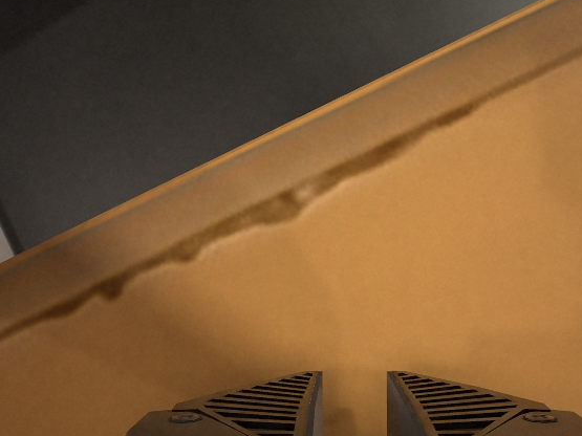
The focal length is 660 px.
> depth from camera for point 277,349
Reply in plain English.
Close to 17.5 cm.
> So is point 277,349 left of the fingers, or right of them? Reply in plain English.
Going by the photo, left.
> What is the current distance between the fingertips and point 286,267? Reply in plain English.
About 4.6 cm.
> In the robot's wrist image, does the tool tip move up or down to aim at point 277,349? Reply in plain English.
Go up.
> How far does point 254,181 sit to either side of the jaws? Reply in plain English.
2.7 cm left, approximately.
> What is the up/down distance the TCP must travel in the tool frame to align with point 254,181? Reply in plain English.
6.2 cm up in the wrist view.
> remaining gripper advance to point 254,181? Reply in plain English.
About 1.9 cm.
